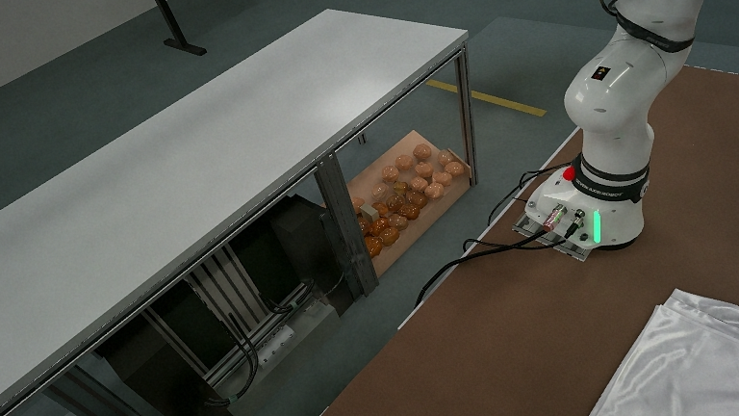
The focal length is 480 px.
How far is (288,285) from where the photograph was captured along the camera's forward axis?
1.78 metres

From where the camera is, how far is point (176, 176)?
4.870ft

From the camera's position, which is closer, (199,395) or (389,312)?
(199,395)

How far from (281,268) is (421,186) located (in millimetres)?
748

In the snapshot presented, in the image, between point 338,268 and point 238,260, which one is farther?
point 338,268

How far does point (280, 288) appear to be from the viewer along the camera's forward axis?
1753 mm

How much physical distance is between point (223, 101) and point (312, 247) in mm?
648

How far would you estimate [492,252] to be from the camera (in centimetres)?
98.0

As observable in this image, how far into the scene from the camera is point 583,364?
80.9 centimetres

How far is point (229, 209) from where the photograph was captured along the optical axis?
131.3 cm

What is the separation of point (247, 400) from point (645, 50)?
1.51m

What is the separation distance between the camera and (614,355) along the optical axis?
2.651 ft

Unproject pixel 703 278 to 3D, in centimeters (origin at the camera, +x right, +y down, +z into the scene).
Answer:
(60.6, 12.8, 87.1)

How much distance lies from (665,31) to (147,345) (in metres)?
1.37

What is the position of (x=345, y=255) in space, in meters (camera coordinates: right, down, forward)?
(-0.086, 0.174, 1.756)

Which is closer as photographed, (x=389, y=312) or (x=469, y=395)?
(x=469, y=395)

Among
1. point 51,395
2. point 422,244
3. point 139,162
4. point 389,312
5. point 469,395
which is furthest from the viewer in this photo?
point 422,244

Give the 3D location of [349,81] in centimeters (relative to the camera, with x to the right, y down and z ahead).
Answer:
(-6.9, -44.1, 167.4)

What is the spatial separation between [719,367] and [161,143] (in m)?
1.62

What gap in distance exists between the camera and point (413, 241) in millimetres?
2069

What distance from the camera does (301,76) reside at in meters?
1.78

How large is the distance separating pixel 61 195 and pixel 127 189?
0.820 feet

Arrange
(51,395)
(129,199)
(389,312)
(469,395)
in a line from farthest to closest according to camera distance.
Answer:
(389,312) > (129,199) > (51,395) > (469,395)
